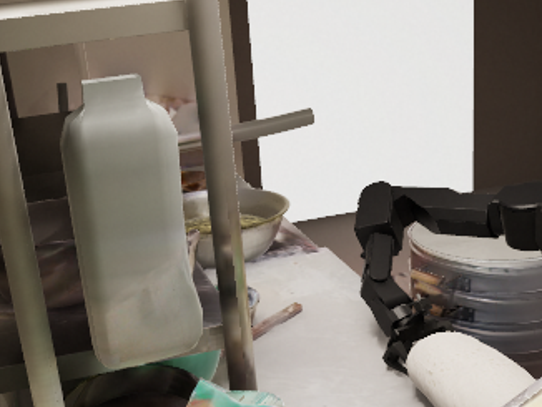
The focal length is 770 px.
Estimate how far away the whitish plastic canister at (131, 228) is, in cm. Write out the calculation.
Actual size ≈ 37.0 cm
Endpoints: (109, 78), (152, 362)
Size in pixels = √((152 - 109)² + (362 - 78)²) = 287 px
Distance = focal length × actual size / size in pixels = 770 × 37.0 / 287 = 99.3 cm
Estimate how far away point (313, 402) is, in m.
1.492
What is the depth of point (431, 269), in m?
2.357
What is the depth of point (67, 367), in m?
1.091
